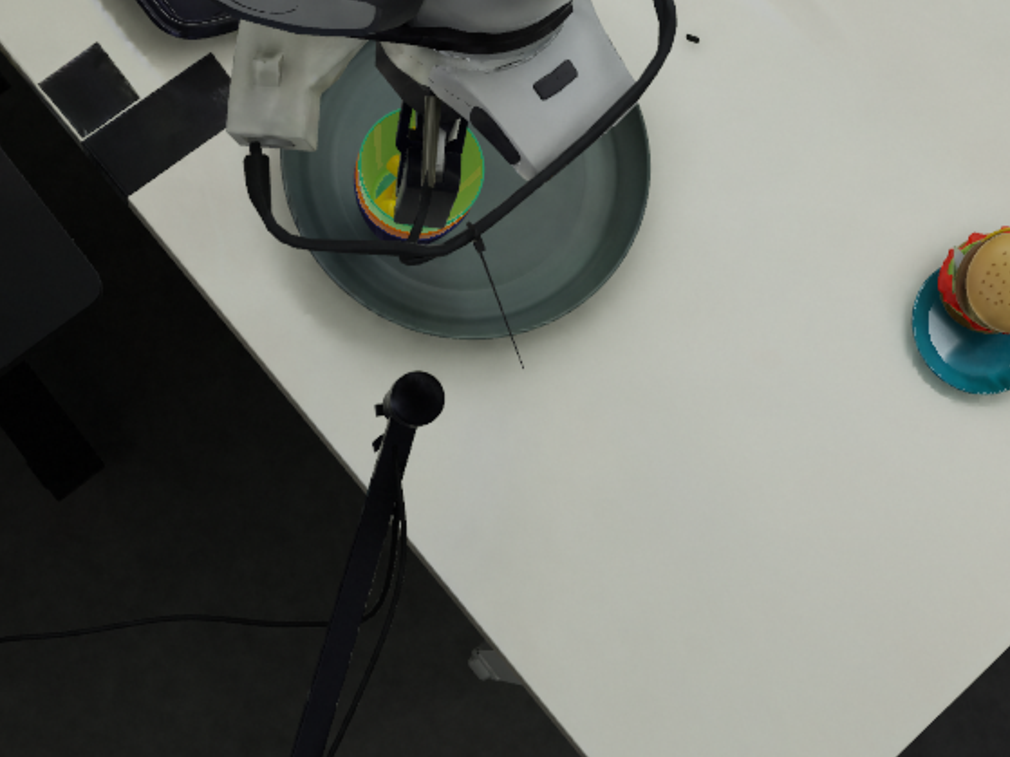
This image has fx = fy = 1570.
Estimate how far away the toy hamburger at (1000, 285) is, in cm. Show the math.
True span: about 7.1 cm
Opposite edges: (1000, 226), (1000, 331)
Apparent span = 331 - 226 = 105 px
Distance = focal length * true span / apparent span = 1570 * 7.1 / 105 = 106.2 cm
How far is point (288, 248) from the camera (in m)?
1.060
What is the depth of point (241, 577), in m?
1.773
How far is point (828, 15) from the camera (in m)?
1.141
